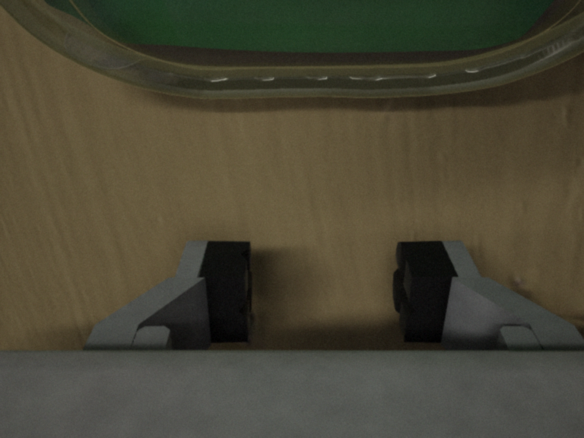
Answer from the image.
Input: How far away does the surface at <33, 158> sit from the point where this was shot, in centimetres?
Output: 14.7 centimetres.
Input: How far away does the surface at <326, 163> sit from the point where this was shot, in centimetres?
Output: 14.7 centimetres.
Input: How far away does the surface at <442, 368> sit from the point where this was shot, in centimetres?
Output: 7.7 centimetres.
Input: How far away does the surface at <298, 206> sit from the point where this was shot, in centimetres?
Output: 15.2 centimetres.
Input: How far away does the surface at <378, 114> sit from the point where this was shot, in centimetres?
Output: 14.2 centimetres.
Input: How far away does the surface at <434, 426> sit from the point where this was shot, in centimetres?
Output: 6.8 centimetres.
